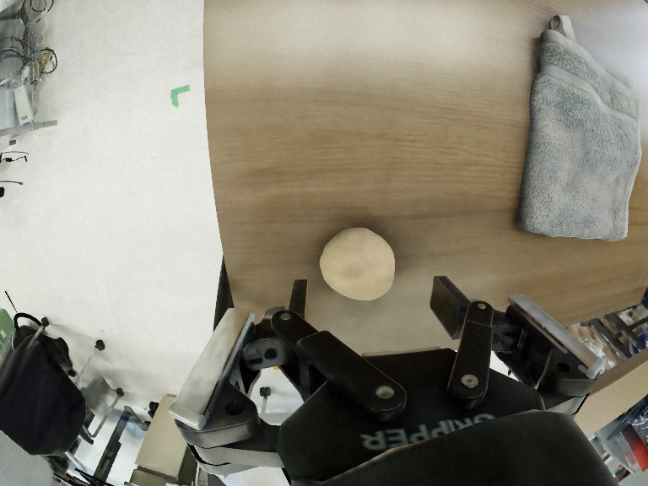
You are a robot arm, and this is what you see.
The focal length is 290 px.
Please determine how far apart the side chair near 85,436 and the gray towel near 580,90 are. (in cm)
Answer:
Looks like 211.5 cm.
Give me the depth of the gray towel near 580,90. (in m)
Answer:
Estimated at 0.137 m.
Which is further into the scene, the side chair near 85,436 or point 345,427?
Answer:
The side chair near 85,436 lies farther out.
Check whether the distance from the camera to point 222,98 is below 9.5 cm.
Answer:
No.
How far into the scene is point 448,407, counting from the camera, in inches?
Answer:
It's 2.6 in away.
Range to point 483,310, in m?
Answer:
It's roughly 0.112 m from the lens.
